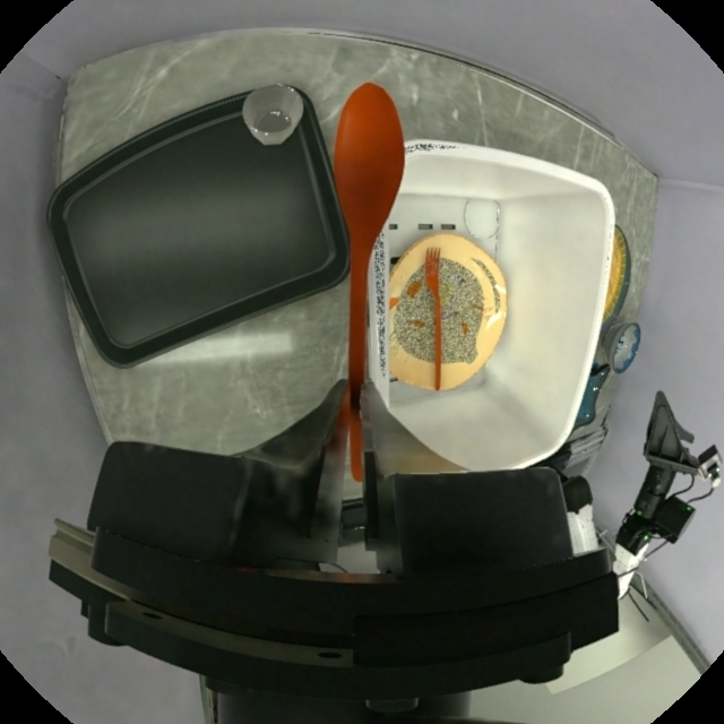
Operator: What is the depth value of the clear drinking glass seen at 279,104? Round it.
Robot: 25 cm
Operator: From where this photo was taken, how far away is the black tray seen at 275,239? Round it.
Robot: 33 cm
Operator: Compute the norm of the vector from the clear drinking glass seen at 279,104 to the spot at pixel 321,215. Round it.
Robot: 14 cm
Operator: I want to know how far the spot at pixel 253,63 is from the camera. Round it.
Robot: 23 cm
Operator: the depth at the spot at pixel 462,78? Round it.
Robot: 29 cm
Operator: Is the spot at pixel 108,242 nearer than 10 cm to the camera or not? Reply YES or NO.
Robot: NO
